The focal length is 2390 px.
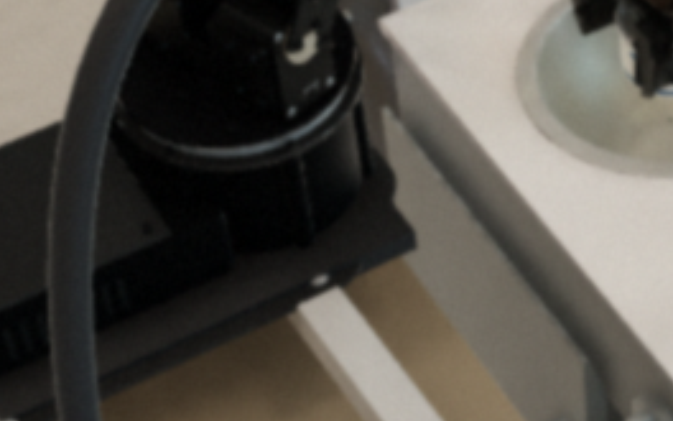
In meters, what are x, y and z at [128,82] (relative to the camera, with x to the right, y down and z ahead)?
(-0.084, -0.052, 0.978)

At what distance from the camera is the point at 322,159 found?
0.979 m

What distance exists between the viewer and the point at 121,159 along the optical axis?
3.271 feet

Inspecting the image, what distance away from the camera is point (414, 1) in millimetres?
1306

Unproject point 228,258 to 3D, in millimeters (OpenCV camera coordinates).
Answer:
(-44, 20, 988)

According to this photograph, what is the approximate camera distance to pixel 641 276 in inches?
45.31

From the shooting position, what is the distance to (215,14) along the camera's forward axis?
3.083ft

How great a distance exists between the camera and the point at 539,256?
1231mm

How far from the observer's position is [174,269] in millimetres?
976

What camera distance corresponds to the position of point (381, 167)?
1.030m

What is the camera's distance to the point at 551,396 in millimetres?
1266

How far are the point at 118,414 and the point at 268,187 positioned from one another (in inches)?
4.80

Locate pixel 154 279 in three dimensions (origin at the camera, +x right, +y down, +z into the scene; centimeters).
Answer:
(-7.4, 2.8, 97.5)
